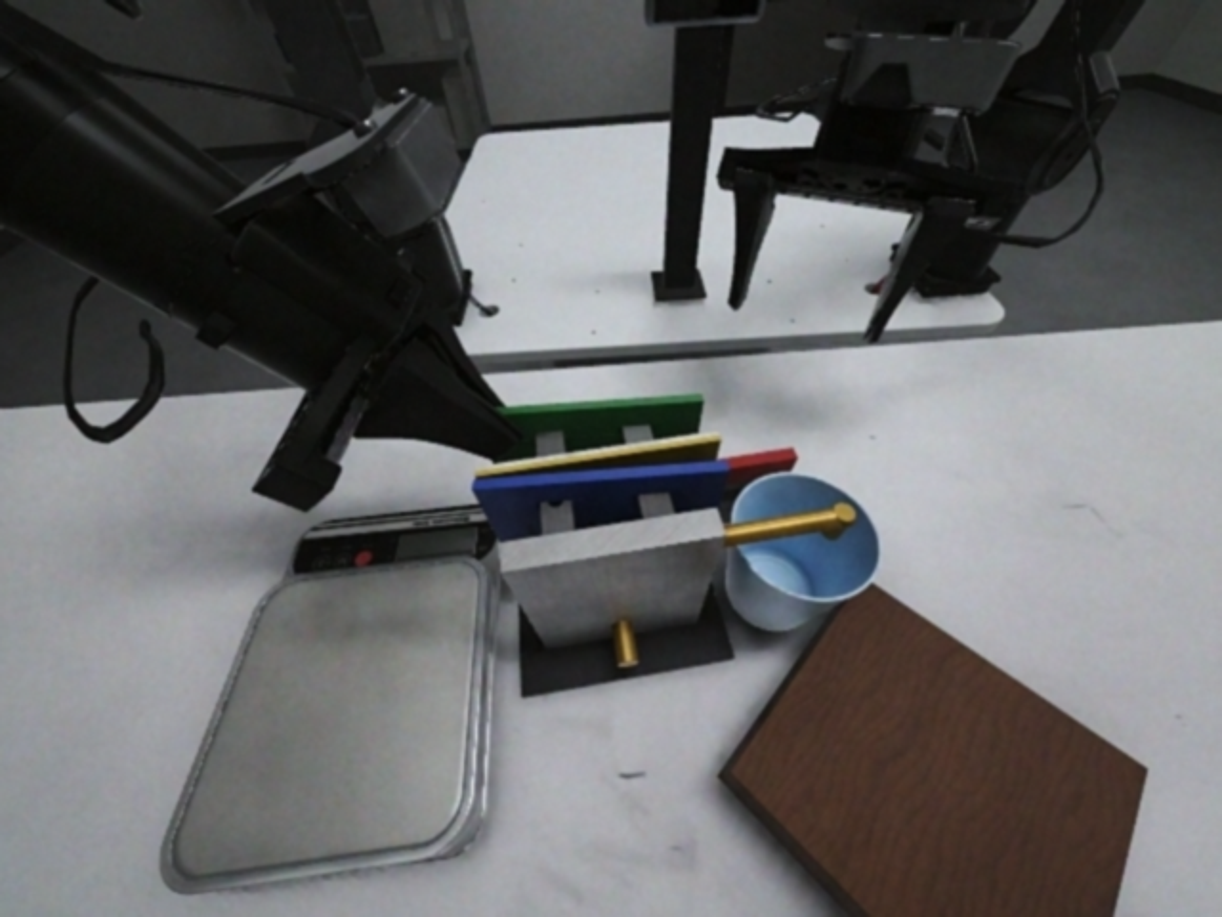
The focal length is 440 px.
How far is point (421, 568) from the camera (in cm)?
27.9
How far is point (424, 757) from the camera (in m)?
0.216
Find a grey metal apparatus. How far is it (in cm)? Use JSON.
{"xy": [604, 575], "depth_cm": 20.0}
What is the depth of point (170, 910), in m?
0.215
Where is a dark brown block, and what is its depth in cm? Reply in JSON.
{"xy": [963, 828], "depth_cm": 18.6}
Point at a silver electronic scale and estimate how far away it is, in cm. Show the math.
Location: (358, 694)
Edge pixels: (321, 876), (340, 519)
Apparent span = √((340 - 321)² + (876 - 519)²) = 358 px
Actual span ≈ 19.7 cm
Depth = focal length · actual span / apparent span = 440 · 19.7 / 358 = 24.2 cm
